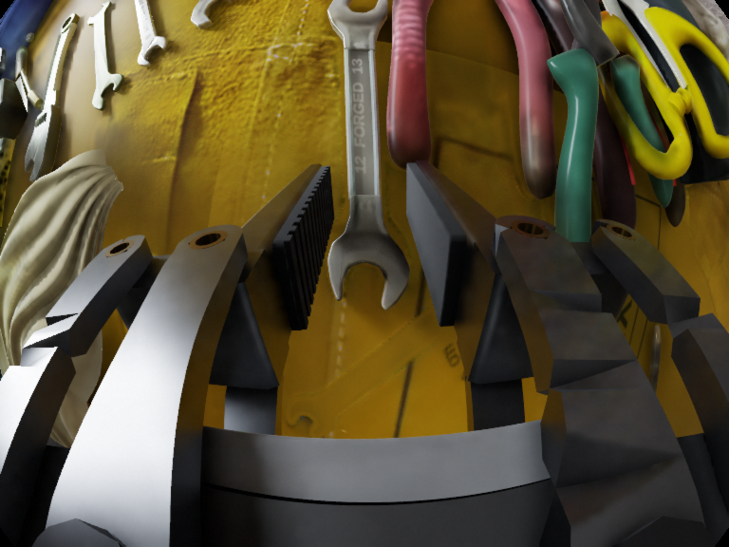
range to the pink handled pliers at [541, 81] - 95 millimetres
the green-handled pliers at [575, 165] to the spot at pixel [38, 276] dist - 241 millimetres
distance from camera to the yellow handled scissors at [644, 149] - 82 millimetres
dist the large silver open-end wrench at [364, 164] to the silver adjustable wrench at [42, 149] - 208 millimetres
